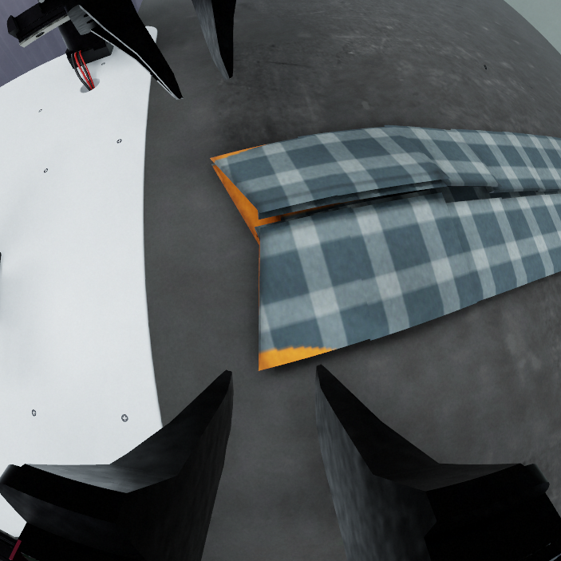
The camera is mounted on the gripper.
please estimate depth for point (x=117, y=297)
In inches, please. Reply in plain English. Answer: Estimated at 8 inches.
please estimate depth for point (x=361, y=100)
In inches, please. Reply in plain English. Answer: Estimated at 10 inches.
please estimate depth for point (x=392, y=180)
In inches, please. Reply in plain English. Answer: Estimated at 7 inches.
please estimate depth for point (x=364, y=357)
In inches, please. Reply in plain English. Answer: Estimated at 7 inches.
